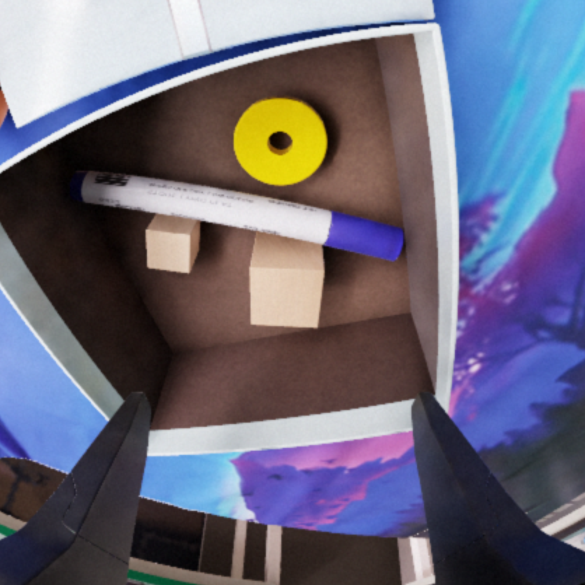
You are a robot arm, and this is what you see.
end effector to the surface at <333, 363> axial: 54 mm
lateral correction for the yellow disc: 8 mm left
forward reach from fingertips to the yellow disc: 79 mm
